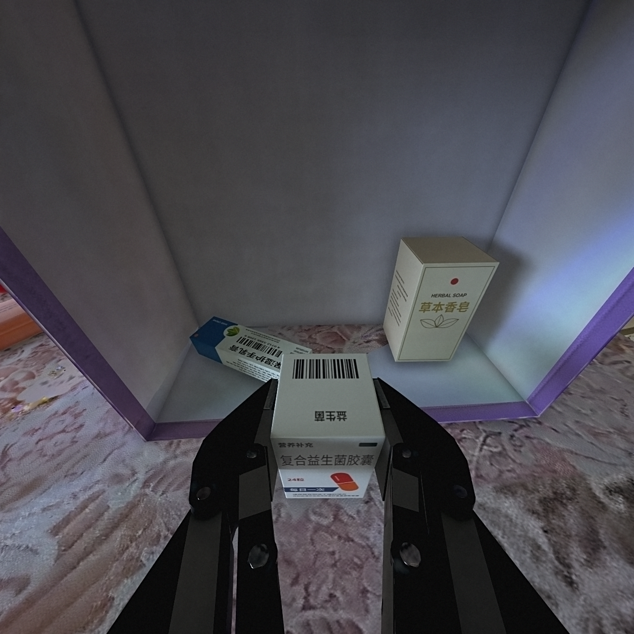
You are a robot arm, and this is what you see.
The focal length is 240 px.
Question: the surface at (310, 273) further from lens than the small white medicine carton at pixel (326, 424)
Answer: yes

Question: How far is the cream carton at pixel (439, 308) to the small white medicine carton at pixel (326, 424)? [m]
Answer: 0.137 m

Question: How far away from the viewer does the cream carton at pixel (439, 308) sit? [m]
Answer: 0.178 m

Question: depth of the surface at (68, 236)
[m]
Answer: 0.126 m

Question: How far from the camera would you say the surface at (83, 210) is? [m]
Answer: 0.134 m

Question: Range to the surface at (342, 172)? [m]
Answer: 0.180 m

